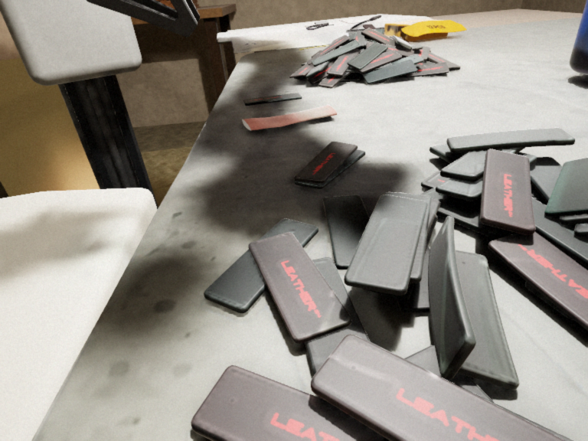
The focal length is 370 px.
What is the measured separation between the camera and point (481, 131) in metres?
0.292

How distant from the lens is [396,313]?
13.9 centimetres

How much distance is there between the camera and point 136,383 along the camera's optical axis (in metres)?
0.122

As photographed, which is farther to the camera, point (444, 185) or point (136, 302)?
point (444, 185)

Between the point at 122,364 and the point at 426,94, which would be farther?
the point at 426,94

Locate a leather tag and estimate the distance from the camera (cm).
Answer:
[301, 283], 14.8 cm

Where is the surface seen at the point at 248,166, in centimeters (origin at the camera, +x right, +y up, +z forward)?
(-3.3, 3.9, 26.8)

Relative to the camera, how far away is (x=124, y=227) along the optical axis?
0.419m

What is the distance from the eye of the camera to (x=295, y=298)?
0.465 ft

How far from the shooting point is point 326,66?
485mm

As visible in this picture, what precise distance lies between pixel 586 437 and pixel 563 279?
58 mm

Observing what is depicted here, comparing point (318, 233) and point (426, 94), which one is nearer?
point (318, 233)

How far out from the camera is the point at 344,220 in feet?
0.623

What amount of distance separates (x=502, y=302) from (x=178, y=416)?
0.397ft

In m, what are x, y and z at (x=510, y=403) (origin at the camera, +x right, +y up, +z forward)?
(0.063, -0.053, 0.107)

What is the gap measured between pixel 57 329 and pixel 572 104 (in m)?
0.480

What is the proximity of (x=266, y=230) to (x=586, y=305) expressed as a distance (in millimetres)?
136

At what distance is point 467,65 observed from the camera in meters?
0.507
